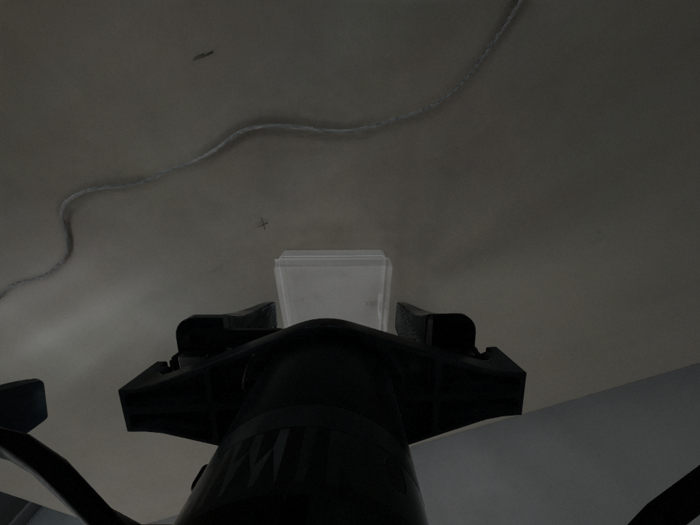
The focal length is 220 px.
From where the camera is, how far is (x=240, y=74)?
0.139 metres

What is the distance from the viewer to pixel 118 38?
13.2 centimetres

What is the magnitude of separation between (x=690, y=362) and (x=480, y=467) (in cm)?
26.9

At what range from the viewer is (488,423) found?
311 mm

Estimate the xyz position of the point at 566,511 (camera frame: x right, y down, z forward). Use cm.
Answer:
(21.8, 25.1, 22.7)

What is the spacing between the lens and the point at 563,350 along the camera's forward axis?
0.248 m

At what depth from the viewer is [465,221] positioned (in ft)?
0.597

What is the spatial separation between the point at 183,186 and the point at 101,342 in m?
0.209

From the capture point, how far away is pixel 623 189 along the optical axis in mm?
172

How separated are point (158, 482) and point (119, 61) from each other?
1.922 feet

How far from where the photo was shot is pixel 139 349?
24.3 centimetres

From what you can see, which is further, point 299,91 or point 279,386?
point 299,91

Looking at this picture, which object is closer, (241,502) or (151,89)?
(241,502)

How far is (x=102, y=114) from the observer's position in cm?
14.8

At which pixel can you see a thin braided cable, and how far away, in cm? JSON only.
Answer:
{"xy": [465, 78], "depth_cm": 13.9}

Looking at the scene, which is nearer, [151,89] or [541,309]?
[151,89]

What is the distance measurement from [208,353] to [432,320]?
0.111 meters

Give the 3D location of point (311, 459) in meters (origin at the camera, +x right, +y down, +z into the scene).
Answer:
(-0.007, 0.037, 0.042)
